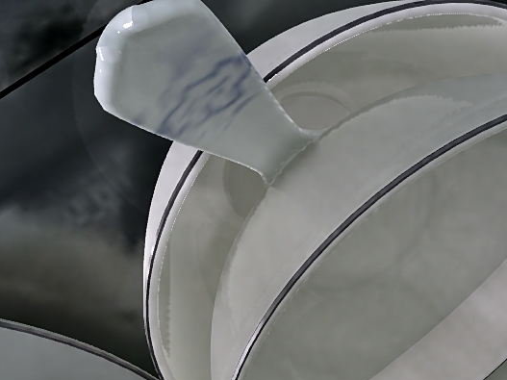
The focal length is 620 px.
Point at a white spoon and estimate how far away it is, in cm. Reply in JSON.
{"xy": [178, 59], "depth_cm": 6.7}
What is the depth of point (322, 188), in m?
0.105
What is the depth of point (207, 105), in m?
0.081
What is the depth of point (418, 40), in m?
0.154
